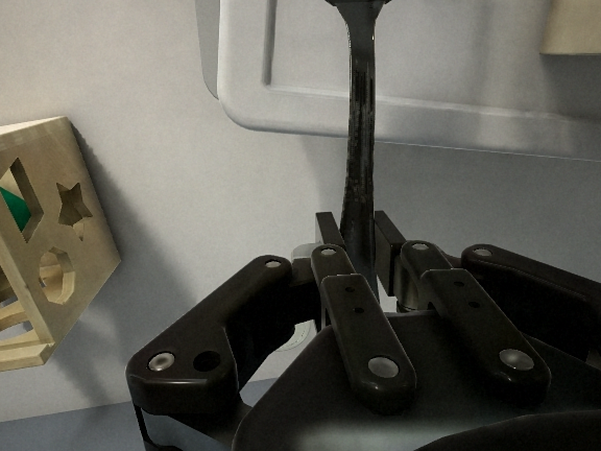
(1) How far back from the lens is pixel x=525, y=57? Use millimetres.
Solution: Somewhere near 214 mm.
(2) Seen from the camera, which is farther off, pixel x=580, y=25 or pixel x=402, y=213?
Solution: The more distant is pixel x=402, y=213.
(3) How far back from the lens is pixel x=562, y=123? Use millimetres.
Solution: Estimated at 224 mm.
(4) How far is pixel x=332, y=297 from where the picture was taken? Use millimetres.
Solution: Its depth is about 95 mm.
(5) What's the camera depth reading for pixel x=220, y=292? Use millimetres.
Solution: 105 mm or so.
